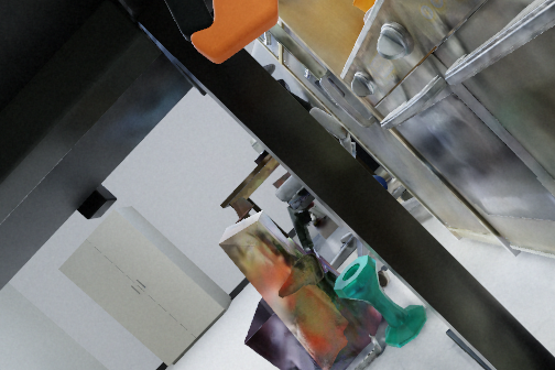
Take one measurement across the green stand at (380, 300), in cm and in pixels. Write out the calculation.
Real size ~ 24.5 cm
Endpoints: (346, 266), (416, 336)
Apparent size = sqrt((416 - 346)**2 + (336 - 266)**2) = 99 px
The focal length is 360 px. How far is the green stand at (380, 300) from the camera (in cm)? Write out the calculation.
Distance = focal length * real size / apparent size = 360 * 24.5 / 99 = 89.1 cm
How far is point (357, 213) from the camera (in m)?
0.373
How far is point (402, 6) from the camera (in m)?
0.445
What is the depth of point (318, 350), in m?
1.003
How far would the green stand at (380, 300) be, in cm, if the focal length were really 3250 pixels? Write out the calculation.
Distance = focal length * real size / apparent size = 3250 * 24.5 / 99 = 804.3 cm
